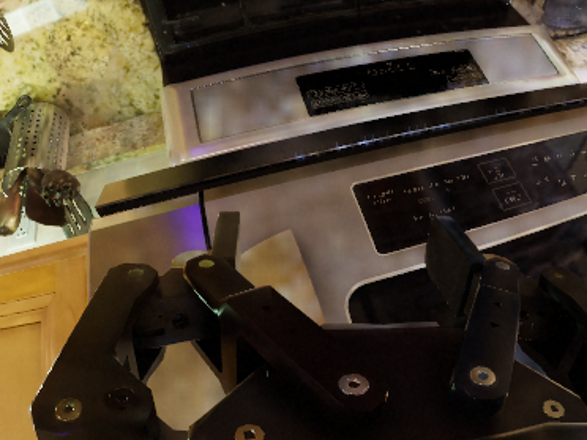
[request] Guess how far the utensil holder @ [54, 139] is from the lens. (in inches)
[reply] Around 28.1 inches.
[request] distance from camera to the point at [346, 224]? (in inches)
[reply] Maybe 9.4 inches.
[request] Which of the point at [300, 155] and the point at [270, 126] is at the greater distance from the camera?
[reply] The farther one is the point at [270, 126].
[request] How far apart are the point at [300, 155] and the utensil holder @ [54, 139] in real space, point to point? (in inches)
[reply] The distance is about 24.8 inches.
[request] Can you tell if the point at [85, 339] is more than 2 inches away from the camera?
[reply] Yes.
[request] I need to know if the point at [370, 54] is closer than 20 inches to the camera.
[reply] No.
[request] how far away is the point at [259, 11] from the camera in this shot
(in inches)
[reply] 28.9 inches or so.
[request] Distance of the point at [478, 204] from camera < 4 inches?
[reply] No.
